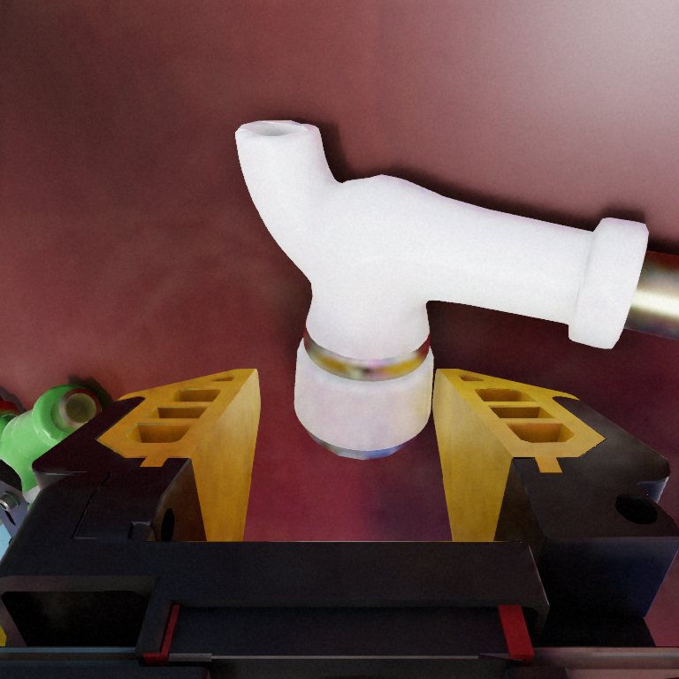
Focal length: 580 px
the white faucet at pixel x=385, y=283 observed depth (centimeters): 13.2
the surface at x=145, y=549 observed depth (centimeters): 7.5
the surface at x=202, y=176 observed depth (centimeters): 17.9
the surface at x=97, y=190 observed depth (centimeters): 20.5
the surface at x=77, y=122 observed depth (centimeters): 19.2
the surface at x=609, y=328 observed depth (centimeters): 11.5
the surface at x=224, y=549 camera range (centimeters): 7.5
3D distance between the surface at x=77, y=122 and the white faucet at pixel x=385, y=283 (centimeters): 12.8
